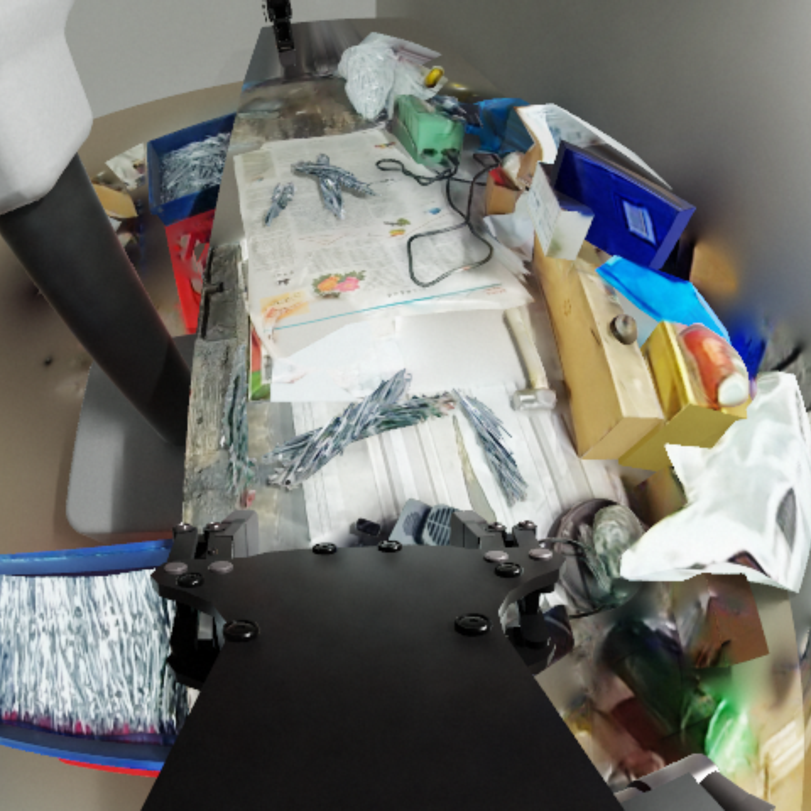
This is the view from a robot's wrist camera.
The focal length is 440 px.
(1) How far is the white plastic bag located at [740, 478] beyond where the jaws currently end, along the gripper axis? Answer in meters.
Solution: 0.123 meters
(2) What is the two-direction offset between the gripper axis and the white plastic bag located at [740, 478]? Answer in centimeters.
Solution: 35.4 centimeters to the right / 2.0 centimeters down
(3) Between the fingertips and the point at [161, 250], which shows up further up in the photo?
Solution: the point at [161, 250]
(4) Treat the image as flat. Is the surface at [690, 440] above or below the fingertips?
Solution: above
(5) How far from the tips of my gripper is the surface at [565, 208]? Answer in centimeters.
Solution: 40.3 centimeters
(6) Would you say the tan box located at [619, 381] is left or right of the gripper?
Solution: right
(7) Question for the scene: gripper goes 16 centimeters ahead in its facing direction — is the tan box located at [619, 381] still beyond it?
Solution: yep
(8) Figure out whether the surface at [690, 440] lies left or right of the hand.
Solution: right
